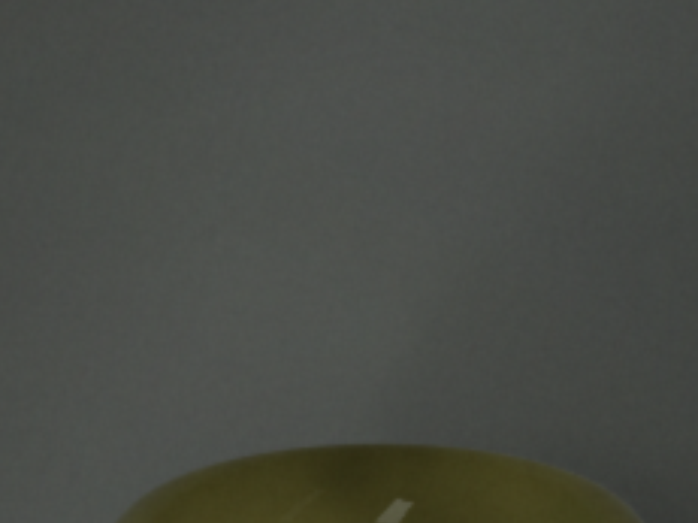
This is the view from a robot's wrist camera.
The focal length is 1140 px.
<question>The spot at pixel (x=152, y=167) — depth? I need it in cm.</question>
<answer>About 28.6 centimetres.</answer>
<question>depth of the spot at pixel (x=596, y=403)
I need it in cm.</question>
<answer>About 25.7 centimetres.</answer>
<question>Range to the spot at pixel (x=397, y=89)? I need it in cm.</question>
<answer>About 28.9 centimetres.</answer>
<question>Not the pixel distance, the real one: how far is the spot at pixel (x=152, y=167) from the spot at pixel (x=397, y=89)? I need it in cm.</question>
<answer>About 6.5 centimetres.</answer>
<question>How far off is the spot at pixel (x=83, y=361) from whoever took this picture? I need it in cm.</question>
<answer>About 27.0 centimetres.</answer>
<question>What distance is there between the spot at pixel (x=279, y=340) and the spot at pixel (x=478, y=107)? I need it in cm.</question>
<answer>About 7.7 centimetres.</answer>
